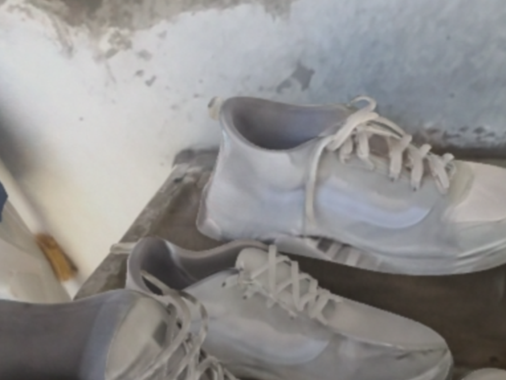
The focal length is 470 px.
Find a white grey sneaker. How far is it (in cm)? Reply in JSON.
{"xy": [327, 160], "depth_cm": 37.9}
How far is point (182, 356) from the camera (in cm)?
29.0
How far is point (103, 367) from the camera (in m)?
0.34
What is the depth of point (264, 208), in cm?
40.9
